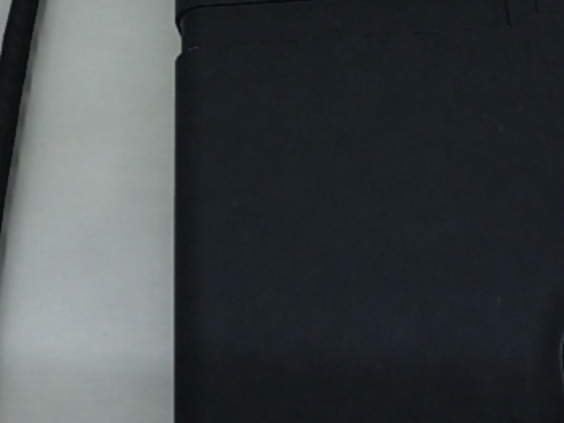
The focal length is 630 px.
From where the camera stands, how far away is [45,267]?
0.20 m

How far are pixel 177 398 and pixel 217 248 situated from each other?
0.03 meters

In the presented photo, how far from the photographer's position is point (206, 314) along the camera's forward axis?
133 millimetres

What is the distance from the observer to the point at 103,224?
0.21m

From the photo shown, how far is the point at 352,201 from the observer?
0.446ft

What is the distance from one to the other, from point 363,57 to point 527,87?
38mm

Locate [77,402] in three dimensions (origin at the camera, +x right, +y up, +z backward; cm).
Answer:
(-5.9, -5.6, -19.2)

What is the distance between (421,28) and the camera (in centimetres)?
14.6

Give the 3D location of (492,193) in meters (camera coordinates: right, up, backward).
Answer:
(0.046, 0.004, -0.133)

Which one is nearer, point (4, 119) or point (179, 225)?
point (179, 225)

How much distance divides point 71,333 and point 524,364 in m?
0.14

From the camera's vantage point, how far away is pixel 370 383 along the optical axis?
0.411ft

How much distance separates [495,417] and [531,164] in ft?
0.18

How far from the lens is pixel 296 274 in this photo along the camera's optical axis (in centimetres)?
13.3

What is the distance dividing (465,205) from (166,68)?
0.12m

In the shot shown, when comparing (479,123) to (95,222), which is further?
(95,222)

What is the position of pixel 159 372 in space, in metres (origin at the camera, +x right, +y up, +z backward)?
(-0.035, -0.047, -0.192)

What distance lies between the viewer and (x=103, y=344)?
196mm

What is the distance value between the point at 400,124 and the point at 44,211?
0.407ft

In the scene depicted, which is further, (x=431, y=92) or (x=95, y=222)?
(x=95, y=222)

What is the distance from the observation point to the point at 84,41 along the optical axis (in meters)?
0.23
